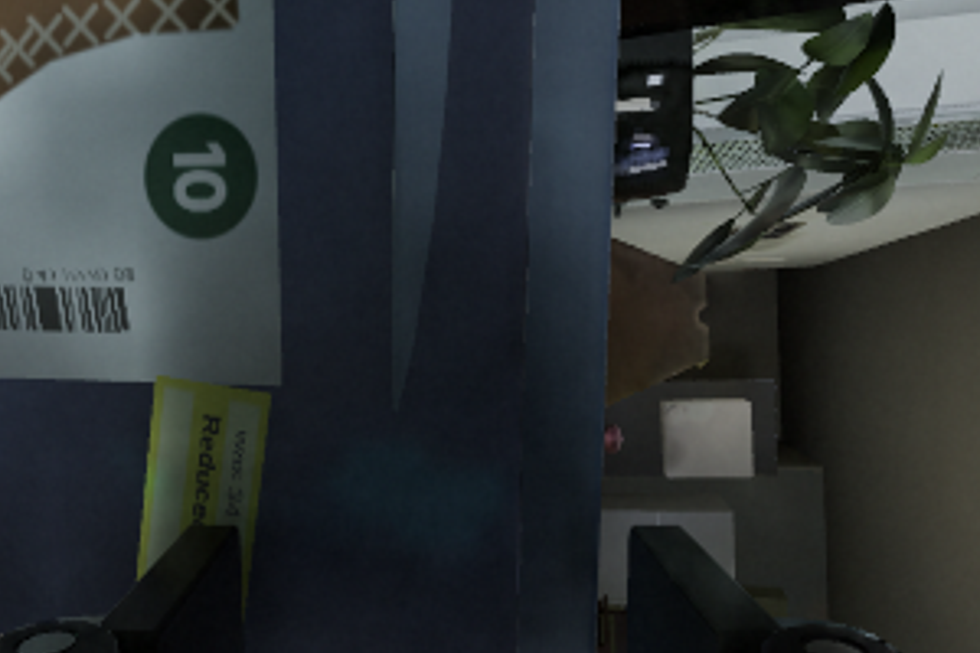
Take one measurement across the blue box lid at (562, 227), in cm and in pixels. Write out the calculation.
Real size ≈ 1.2 cm
Edges: (529, 226), (610, 229)
Size in the image = √((610 - 529)² + (229 - 226)²) = 81 px
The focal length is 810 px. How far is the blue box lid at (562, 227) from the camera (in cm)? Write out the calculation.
Distance from the camera = focal length × real size / size in the image = 810 × 1.2 / 81 = 12.0 cm
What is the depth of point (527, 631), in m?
0.124
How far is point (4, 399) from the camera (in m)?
0.136
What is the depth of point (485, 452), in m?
0.119
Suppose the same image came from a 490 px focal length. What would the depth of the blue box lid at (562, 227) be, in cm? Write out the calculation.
Distance from the camera = focal length × real size / size in the image = 490 × 1.2 / 81 = 7.3 cm
